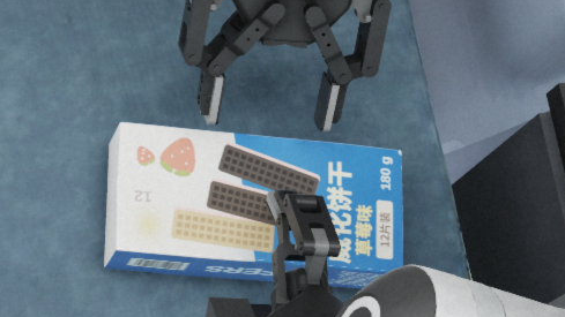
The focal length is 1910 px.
Compared with the spot at x=193, y=54, the spot at x=556, y=224 is farther from the lens by 0.2 meters.
Compared with the spot at x=202, y=8, the spot at x=426, y=99 is farther from the lens by 0.2 meters.
The spot at x=396, y=199 is at a depth of 1.4 meters.
Relative to the camera, the spot at x=437, y=166 sits at a depth of 1.5 meters.
The camera sees the spot at x=239, y=221 at a depth of 1.4 meters.
The direct distance between the spot at x=437, y=166 and the spot at x=239, y=221 works out to 0.2 meters.
As the crow flies, the spot at x=556, y=224 to the spot at x=202, y=8 is 0.4 meters.
